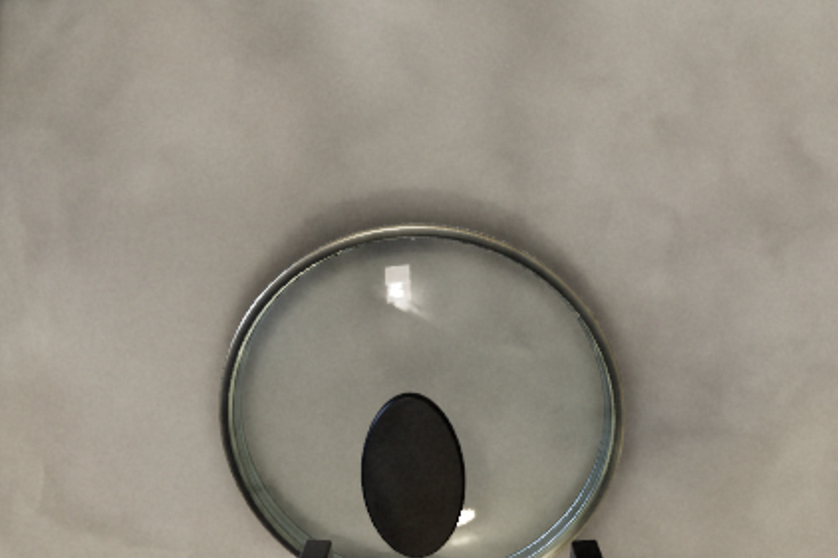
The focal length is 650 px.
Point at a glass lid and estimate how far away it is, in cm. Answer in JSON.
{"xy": [493, 380], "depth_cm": 23.6}
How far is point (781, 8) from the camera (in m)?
0.244
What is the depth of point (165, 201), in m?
0.256
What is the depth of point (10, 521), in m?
0.277
